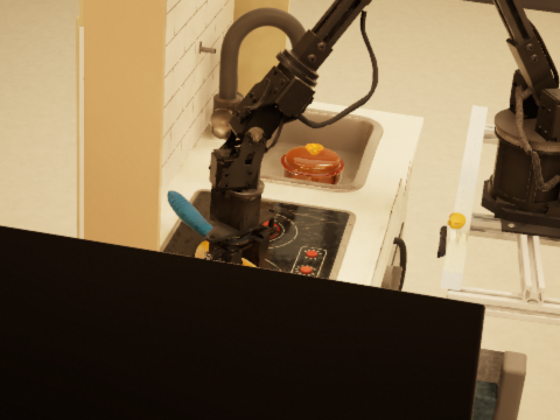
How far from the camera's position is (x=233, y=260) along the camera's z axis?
1275mm

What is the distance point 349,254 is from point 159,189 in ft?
0.96

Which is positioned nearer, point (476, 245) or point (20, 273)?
point (20, 273)

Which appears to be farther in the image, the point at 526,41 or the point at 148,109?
the point at 526,41

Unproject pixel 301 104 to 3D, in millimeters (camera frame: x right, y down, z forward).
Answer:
(21, -100, 1203)

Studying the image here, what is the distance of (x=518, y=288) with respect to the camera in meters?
2.73

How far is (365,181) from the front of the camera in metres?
1.57

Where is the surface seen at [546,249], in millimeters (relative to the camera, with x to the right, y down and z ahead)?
(615, 90, 2904)

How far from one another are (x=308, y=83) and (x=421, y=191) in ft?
6.40

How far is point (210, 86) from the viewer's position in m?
1.67

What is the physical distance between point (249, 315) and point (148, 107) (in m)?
0.35

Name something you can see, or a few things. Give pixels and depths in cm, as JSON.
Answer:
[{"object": "round translucent amber cookware", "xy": [321, 166], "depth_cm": 166.1}, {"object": "tap spout", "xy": [225, 76], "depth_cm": 161.7}]

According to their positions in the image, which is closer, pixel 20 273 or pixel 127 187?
pixel 20 273

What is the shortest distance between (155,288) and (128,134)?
315 mm

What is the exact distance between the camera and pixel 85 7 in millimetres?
1122

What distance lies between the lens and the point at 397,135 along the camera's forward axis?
170.4cm

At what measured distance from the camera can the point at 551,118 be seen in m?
1.29

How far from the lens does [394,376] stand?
0.81 metres
